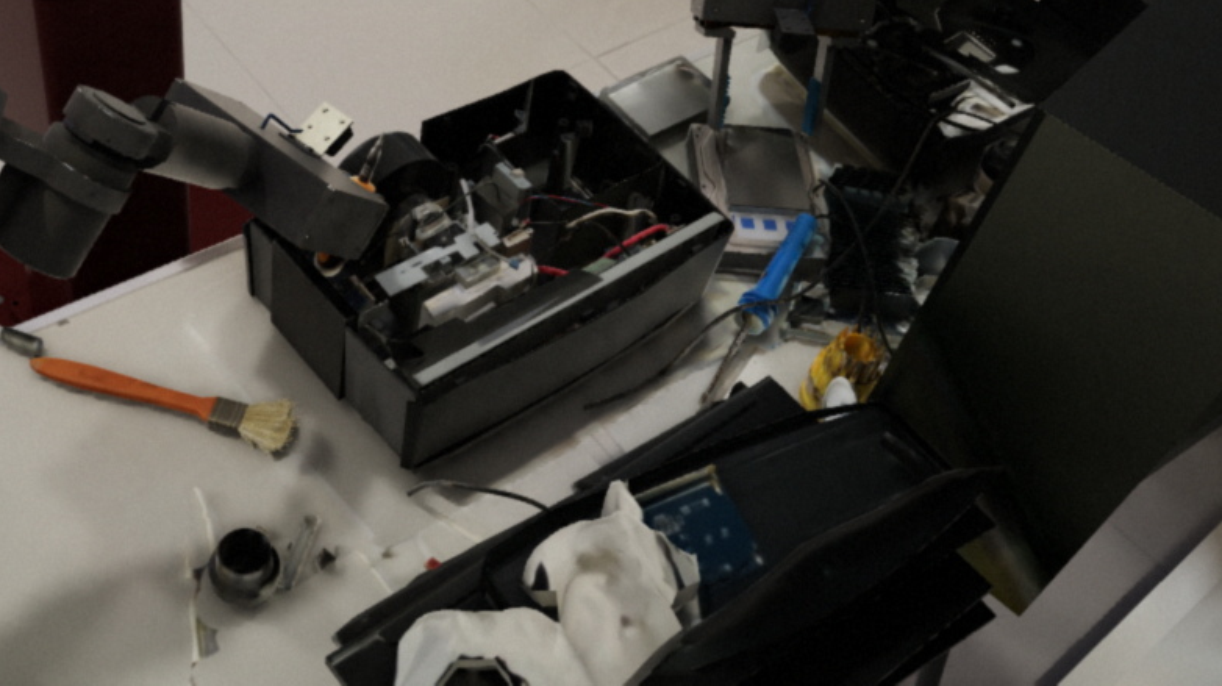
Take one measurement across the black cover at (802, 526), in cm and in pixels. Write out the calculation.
Actual size: about 13.7 cm
Edges: (761, 426), (841, 620)
Size in the image = sqrt((841 - 761)^2 + (620 - 426)^2) = 210 px
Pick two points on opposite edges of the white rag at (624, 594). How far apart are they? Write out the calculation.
Actual size: about 9.5 cm
Edges: (566, 526), (671, 650)
Size in the image = sqrt((671 - 566)^2 + (650 - 526)^2) = 162 px
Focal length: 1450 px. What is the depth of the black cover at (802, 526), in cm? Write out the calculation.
Distance from the camera = focal length * actual size / size in the image = 1450 * 13.7 / 210 = 94.6 cm
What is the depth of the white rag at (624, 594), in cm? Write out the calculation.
Distance from the camera = focal length * actual size / size in the image = 1450 * 9.5 / 162 = 85.0 cm
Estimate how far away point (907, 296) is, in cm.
115.9
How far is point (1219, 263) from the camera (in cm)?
76.7
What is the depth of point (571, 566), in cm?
86.1
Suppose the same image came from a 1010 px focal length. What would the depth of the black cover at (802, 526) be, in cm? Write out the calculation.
Distance from the camera = focal length * actual size / size in the image = 1010 * 13.7 / 210 = 65.9 cm
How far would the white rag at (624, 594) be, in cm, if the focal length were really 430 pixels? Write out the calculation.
Distance from the camera = focal length * actual size / size in the image = 430 * 9.5 / 162 = 25.2 cm
